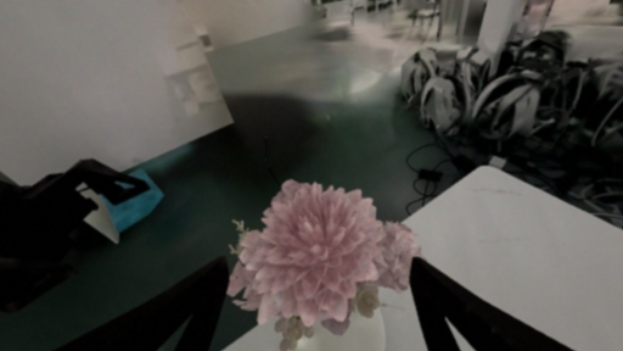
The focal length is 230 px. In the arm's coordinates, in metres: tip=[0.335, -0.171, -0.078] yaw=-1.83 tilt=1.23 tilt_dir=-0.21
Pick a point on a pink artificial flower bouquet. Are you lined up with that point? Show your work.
Pink artificial flower bouquet: at (320, 269)
Where the gripper would land if lowered straight down: (321, 273)
Offset right in the image ≈ -0.001 m
Offset up in the image ≈ 0.003 m
Image right, in the arm's axes = (cos(yaw), sin(yaw)) = (cos(-1.83), sin(-1.83)) = (-0.256, -0.967)
Image up, in the arm's axes = (-sin(yaw), cos(yaw)) = (0.967, -0.256)
Move = offset right * image right + offset up * image up = -0.001 * (-0.256, -0.967) + 0.003 * (0.967, -0.256) = (0.003, 0.000) m
Target = tip + move = (0.335, -0.171) + (0.003, 0.000) = (0.338, -0.171) m
Length of the move = sqrt(0.003^2 + 0.000^2) = 0.003 m
Lined up (within 0.02 m)? 0.003 < 0.02, so yes
